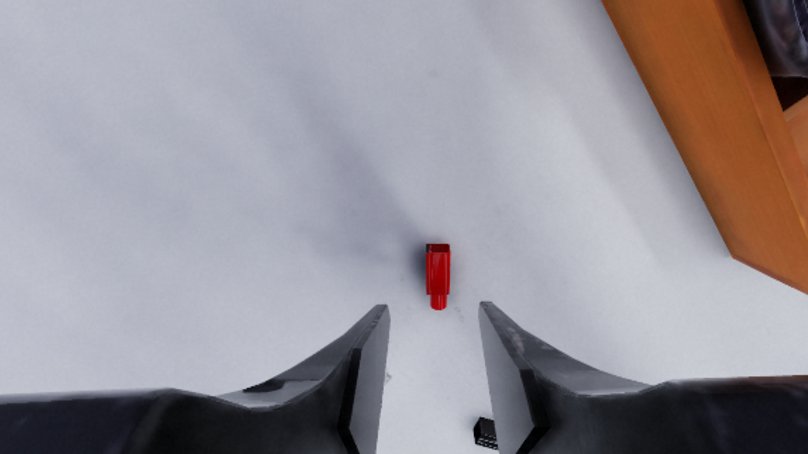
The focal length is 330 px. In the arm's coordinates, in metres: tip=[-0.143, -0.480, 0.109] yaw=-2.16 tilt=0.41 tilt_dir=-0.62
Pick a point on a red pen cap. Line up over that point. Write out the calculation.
Red pen cap: pixel (439, 260)
Spot straight below the gripper: (430, 274)
Offset right in the image ≈ 0.004 m
Offset up in the image ≈ 0.007 m
Image right, in the arm's axes = (cos(yaw), sin(yaw)) = (cos(-2.16), sin(-2.16)) = (-0.556, -0.831)
Image up, in the arm's axes = (-sin(yaw), cos(yaw)) = (0.831, -0.556)
Move = offset right · image right + offset up · image up = 0.004 · (-0.556, -0.831) + 0.007 · (0.831, -0.556) = (0.004, -0.007) m
Target = tip + move = (-0.143, -0.480) + (0.004, -0.007) = (-0.139, -0.487) m
Distance to move = √(0.004² + (-0.007)²) = 0.008 m
Lined up already (within 0.02 m)? 0.008 < 0.02, so yes
